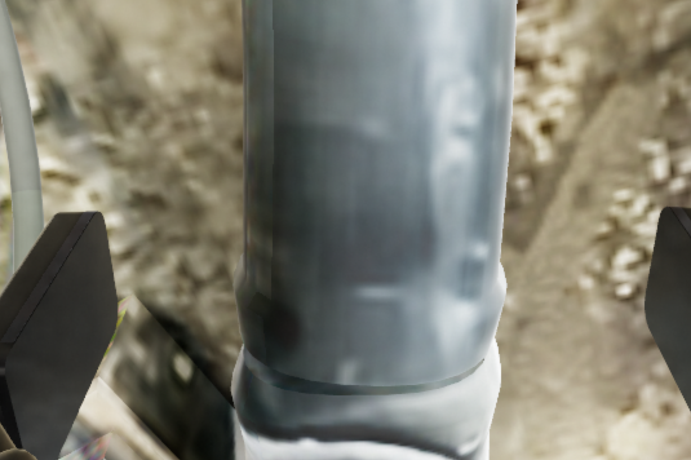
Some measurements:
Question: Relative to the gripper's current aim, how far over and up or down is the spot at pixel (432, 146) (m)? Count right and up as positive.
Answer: (0.010, 0.007)

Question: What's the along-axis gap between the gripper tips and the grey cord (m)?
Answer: 0.023

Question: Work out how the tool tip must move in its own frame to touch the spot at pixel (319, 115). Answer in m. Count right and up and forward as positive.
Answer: (-0.011, 0.013, 0.014)

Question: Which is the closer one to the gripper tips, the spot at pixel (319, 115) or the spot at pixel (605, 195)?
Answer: spot at pixel (319, 115)

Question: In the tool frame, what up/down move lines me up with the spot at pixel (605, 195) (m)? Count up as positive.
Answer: -0.032

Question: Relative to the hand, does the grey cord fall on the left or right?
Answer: left

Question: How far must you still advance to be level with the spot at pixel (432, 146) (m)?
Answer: 0.014

